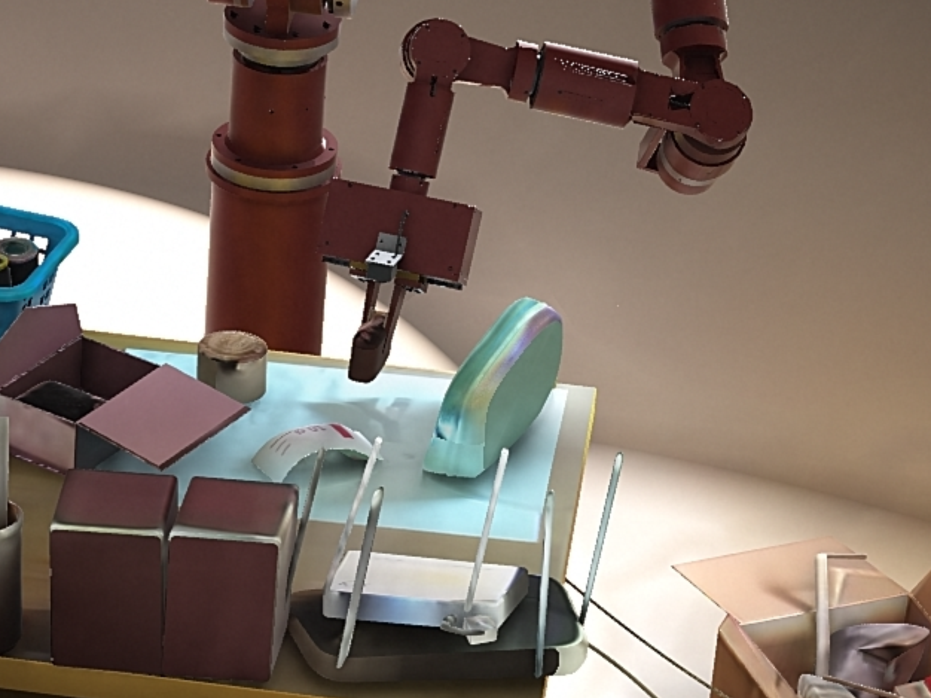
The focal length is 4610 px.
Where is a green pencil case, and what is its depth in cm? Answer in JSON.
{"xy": [510, 362], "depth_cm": 428.9}
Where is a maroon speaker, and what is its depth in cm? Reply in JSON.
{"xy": [219, 606], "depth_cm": 394.6}
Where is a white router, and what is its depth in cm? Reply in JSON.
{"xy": [388, 600], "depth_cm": 397.7}
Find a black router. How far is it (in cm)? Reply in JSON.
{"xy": [537, 631], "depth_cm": 402.3}
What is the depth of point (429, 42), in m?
4.388
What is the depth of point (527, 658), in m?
3.996
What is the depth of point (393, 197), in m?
4.373
